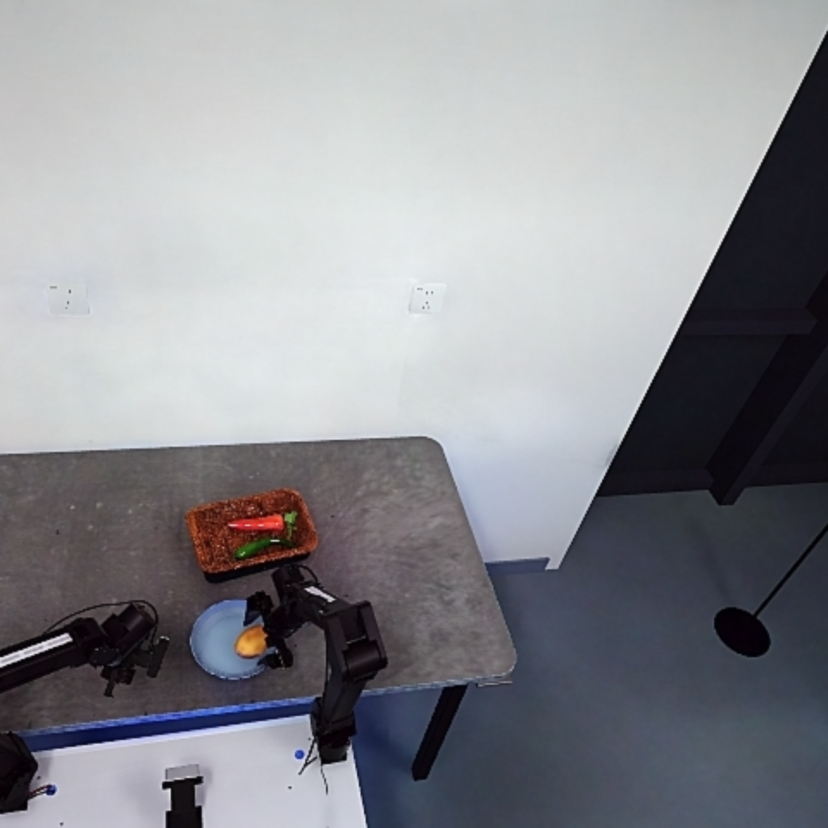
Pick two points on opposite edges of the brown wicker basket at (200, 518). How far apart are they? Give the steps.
Actual span ≈ 28.9 cm
Edge pixels: (193, 542), (310, 516)
Apparent span = √((310 - 193)² + (542 - 516)²) = 120 px
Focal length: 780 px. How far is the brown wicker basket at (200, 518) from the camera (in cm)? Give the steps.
Depth = focal length · actual span / apparent span = 780 · 28.9 / 120 = 187.8 cm
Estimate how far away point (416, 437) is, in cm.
230.2
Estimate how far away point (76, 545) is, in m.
1.874
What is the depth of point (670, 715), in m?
2.580
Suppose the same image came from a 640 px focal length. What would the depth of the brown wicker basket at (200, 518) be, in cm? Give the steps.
Depth = focal length · actual span / apparent span = 640 · 28.9 / 120 = 154.1 cm
